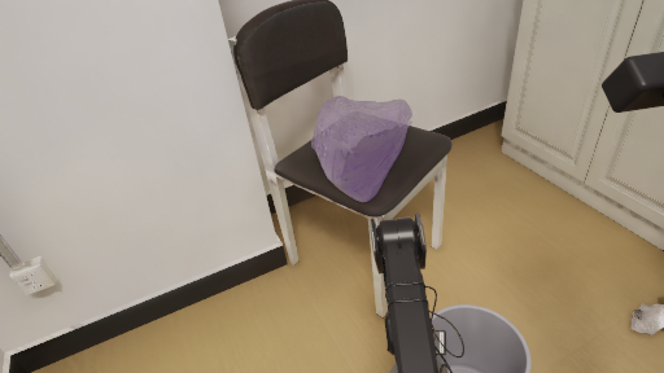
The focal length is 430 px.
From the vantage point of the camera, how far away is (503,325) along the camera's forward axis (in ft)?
3.199

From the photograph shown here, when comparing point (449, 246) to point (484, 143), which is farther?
point (484, 143)

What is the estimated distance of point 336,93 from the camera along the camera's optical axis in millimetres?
1389

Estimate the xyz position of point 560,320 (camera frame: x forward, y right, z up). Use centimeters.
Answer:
(121.7, 64.5, -37.8)

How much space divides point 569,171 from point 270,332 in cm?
119.4

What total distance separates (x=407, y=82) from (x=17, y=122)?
1289 millimetres

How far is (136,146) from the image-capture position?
1057mm

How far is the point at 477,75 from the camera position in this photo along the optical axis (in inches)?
74.44

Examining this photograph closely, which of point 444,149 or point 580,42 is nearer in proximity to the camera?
point 444,149

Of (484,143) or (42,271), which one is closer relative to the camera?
(42,271)

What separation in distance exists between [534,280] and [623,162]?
0.476 metres

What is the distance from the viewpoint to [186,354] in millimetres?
1248

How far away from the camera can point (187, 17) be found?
957 millimetres

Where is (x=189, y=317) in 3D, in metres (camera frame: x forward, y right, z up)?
(1.348, -0.444, -0.411)

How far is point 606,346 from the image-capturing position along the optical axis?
1.144 meters

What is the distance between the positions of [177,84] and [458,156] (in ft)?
4.184

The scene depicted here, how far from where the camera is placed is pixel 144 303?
1.302 m
